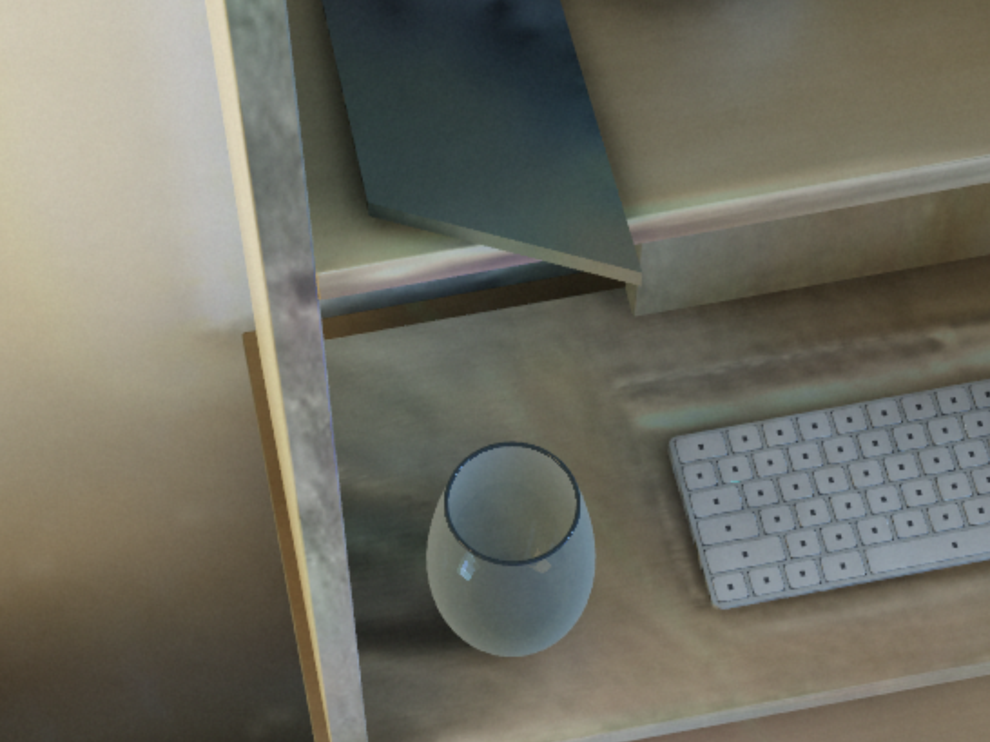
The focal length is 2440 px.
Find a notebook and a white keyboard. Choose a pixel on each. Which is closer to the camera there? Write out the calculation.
Notebook: pixel (427, 31), depth ≈ 86.3 cm
White keyboard: pixel (965, 458), depth ≈ 127.4 cm
Depths: 86.3 < 127.4
Closer: notebook
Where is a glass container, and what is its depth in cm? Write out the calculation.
Location: (504, 523)
Edge pixels: (510, 441), (510, 656)
Size in pixels = 656 - 441 = 215 px
True size ≈ 10.8 cm
Depth = focal length · true size / size in pixels = 2440 · 10.8 / 215 = 122.6 cm
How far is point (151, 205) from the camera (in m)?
1.250
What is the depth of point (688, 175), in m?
0.830
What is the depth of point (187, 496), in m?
1.526
